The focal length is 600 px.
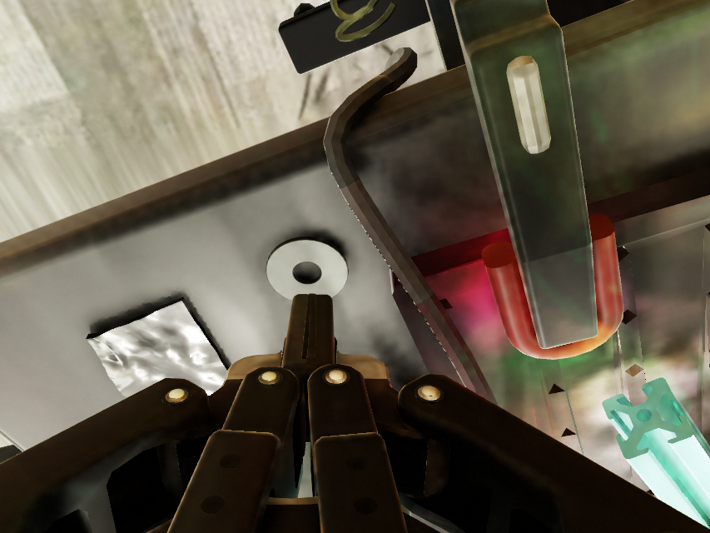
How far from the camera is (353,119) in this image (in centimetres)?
15.8

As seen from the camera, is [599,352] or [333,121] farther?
[599,352]

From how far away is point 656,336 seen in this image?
188 mm

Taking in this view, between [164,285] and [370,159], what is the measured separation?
0.252ft

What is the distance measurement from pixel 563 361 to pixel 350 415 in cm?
10.6

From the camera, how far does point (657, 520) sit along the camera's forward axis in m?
0.091

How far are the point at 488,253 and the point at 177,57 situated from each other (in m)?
0.884

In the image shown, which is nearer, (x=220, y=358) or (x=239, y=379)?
(x=239, y=379)

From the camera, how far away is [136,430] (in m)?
0.109

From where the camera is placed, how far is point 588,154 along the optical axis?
16.0 cm

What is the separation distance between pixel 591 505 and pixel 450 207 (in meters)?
0.094

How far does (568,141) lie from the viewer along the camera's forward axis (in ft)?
0.386

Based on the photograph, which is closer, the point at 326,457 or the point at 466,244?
the point at 326,457

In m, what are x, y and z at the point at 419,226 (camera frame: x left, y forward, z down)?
(-0.019, 0.174, -0.012)

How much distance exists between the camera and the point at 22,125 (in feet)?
3.241

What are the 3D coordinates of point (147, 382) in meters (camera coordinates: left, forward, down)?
(0.072, 0.208, 0.040)

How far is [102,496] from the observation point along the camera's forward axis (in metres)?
0.105

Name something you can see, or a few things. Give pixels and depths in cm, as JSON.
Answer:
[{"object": "washer", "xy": [305, 251], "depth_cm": 17.6}]
